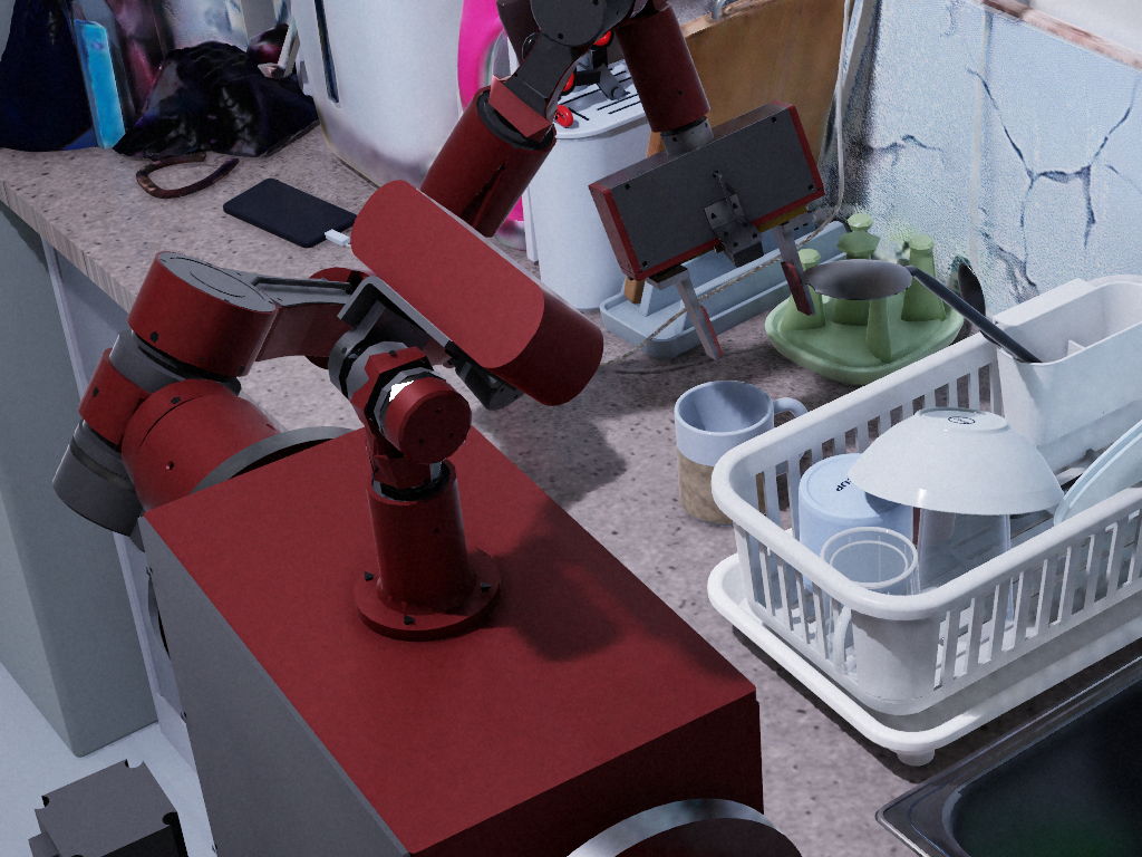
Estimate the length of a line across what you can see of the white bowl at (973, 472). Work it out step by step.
True size ≈ 12.8 cm
Edge pixels: (864, 451), (1050, 469)
Size in the image = sqrt((1050 - 864)^2 + (469 - 451)^2) = 187 px
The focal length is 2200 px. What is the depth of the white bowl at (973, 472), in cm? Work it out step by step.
Distance from the camera = focal length * true size / size in the image = 2200 * 12.8 / 187 = 150.6 cm
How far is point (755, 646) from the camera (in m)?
1.650
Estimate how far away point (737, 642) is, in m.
1.656
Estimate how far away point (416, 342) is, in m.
1.026
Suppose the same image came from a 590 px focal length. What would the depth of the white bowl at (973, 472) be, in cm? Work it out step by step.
Distance from the camera = focal length * true size / size in the image = 590 * 12.8 / 187 = 40.4 cm
